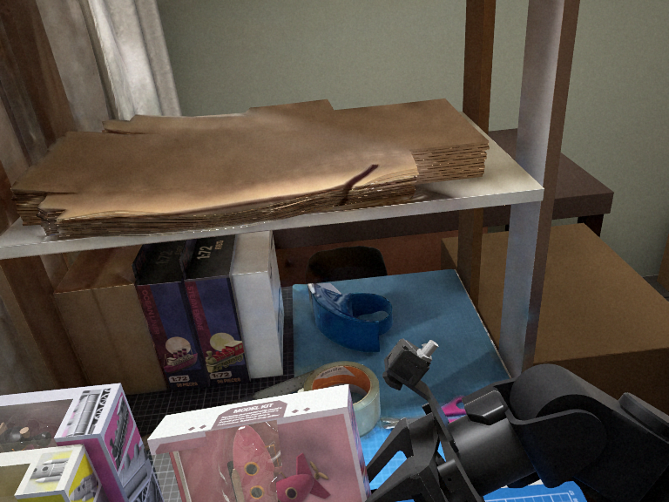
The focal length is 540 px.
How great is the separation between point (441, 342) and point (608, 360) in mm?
269

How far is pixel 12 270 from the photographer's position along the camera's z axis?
620 mm

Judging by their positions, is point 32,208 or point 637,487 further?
point 32,208

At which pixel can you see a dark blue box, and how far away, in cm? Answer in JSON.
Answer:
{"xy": [210, 311], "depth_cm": 71.9}

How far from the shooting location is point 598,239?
1148 mm

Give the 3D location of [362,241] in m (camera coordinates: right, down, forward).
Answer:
(0.073, -0.024, 1.390)

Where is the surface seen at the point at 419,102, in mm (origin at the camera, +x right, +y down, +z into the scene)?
(121, -212, 770)

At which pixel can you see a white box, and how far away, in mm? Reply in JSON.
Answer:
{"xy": [265, 313], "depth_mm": 741}

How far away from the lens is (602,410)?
1.238 ft

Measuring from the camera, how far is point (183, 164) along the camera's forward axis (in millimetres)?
649

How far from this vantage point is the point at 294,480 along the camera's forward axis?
0.407m

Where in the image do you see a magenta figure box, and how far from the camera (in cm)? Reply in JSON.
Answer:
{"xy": [117, 447], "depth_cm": 48.8}

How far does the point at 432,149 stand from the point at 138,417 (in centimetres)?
53.4

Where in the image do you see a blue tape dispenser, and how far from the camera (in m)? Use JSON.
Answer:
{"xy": [328, 318], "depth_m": 0.839}

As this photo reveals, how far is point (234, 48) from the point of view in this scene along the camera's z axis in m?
1.678

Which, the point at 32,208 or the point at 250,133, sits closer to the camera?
the point at 32,208

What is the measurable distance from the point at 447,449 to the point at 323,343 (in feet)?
1.582

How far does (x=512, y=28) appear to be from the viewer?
171.0 cm

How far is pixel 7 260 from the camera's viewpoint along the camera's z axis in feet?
2.009

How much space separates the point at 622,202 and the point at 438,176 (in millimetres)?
1726

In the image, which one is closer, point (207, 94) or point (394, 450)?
point (394, 450)
